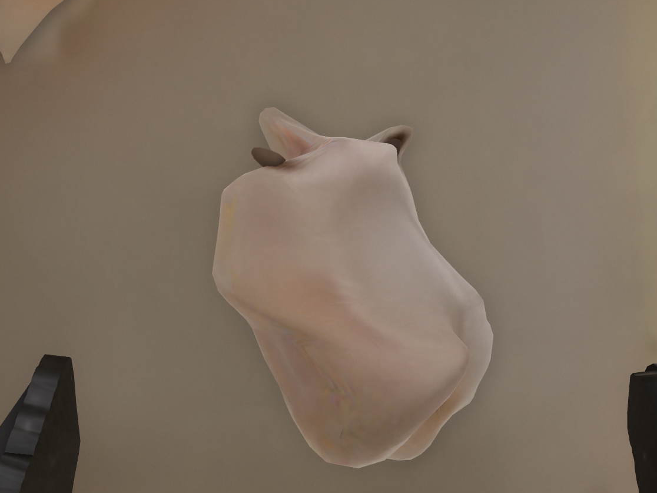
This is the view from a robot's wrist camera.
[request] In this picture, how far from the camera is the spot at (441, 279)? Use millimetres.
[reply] Roughly 117 mm.
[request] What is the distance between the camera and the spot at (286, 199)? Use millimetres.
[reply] Roughly 113 mm.
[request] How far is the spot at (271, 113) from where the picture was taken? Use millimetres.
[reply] Roughly 141 mm.
